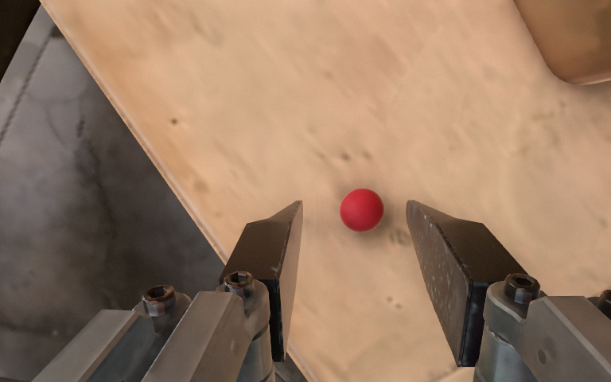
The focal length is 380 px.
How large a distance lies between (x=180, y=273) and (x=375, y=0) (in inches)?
8.56

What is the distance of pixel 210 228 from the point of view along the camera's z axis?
145 millimetres

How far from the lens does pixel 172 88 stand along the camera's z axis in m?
0.138

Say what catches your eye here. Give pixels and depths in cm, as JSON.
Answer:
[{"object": "small red ball", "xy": [371, 209], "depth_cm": 12.4}]

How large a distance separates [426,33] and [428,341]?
114 millimetres

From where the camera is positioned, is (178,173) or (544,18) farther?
(178,173)

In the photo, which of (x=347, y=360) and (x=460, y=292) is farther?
(x=347, y=360)

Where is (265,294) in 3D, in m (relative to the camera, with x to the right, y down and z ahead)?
(-0.007, 0.018, 0.066)

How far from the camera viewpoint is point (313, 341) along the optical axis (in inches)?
5.85

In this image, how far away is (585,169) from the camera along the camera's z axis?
0.133m

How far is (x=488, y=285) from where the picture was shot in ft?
0.230

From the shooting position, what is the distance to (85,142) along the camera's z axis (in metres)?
0.259

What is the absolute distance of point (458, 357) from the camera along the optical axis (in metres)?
0.076

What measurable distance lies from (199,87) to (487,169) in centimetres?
10.8

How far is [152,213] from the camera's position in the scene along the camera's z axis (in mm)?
263

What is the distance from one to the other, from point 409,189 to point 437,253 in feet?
0.163

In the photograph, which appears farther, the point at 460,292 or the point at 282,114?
the point at 282,114

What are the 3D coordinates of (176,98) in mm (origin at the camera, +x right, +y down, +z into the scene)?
(-47, -34, 138)
